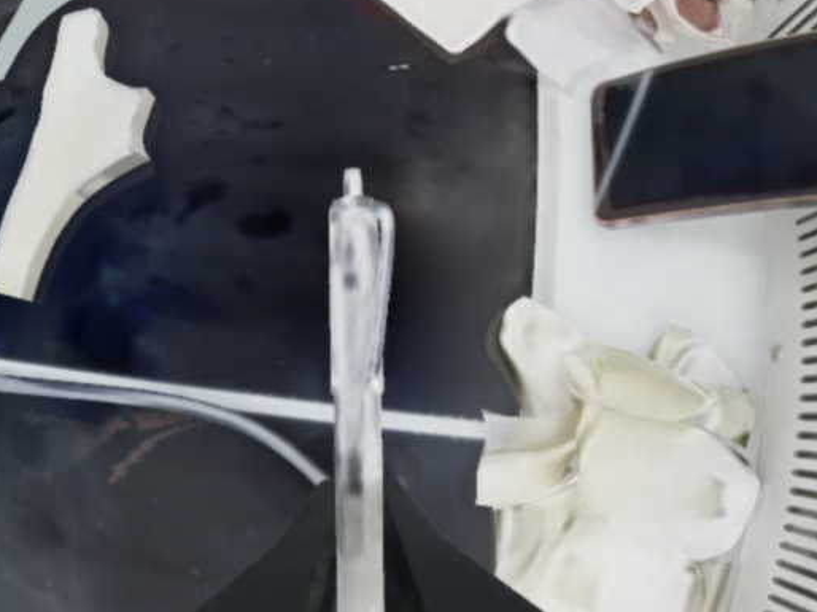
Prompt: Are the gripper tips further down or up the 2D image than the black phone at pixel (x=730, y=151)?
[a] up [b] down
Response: [b] down

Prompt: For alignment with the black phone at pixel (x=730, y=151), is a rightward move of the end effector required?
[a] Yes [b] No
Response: [a] Yes

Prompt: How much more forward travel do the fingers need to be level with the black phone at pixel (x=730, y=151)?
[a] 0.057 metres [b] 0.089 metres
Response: [b] 0.089 metres

